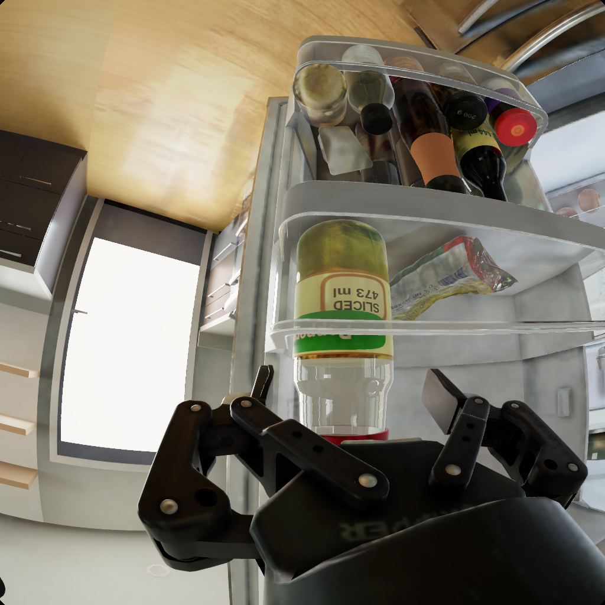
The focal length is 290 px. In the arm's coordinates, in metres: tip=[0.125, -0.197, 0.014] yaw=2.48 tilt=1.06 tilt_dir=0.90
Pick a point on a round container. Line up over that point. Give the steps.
Round container: at (312, 84)
Where the gripper would land: (346, 211)
Gap right in the image ≈ -0.028 m
Gap up in the image ≈ 0.012 m
Image right, in the arm's axes = (cos(yaw), sin(yaw)) = (cos(2.48), sin(2.48)) = (-0.789, 0.614)
Image up, in the arm's axes = (-sin(yaw), cos(yaw)) = (-0.614, -0.789)
Move = gap right × image right + gap up × image up = -0.028 × (-0.789, 0.614) + 0.012 × (-0.614, -0.789) = (0.015, -0.027) m
Target = tip + move = (0.125, -0.197) + (0.015, -0.027) = (0.140, -0.224) m
Distance to move = √(0.015² + (-0.027)²) = 0.031 m
Already lined up (within 0.02 m)? 0.031 ≥ 0.02, so no
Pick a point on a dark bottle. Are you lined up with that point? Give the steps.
Dark bottle: at (420, 113)
Where the gripper would land: (346, 211)
Gap right in the image ≈ 0.080 m
Gap up in the image ≈ 0.011 m
Image right, in the arm's axes = (cos(yaw), sin(yaw)) = (cos(2.48), sin(2.48)) = (-0.789, 0.614)
Image up, in the arm's axes = (-sin(yaw), cos(yaw)) = (-0.614, -0.789)
Move = gap right × image right + gap up × image up = 0.080 × (-0.789, 0.614) + 0.011 × (-0.614, -0.789) = (-0.070, 0.040) m
Target = tip + move = (0.125, -0.197) + (-0.070, 0.040) = (0.055, -0.157) m
Distance to move = √((-0.070)² + 0.040²) = 0.081 m
Lined up (within 0.02 m)? 0.081 ≥ 0.02, so no
